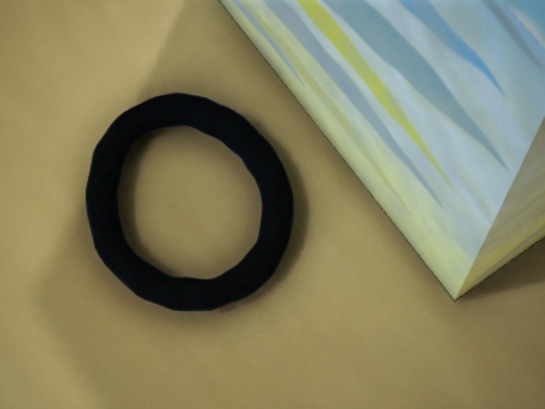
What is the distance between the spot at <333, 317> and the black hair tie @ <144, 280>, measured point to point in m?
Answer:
0.045m
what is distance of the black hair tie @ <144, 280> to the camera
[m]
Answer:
0.275m
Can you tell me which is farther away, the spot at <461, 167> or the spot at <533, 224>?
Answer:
the spot at <533, 224>
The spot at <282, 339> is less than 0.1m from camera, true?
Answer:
no
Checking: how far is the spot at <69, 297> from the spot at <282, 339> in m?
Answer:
0.052m
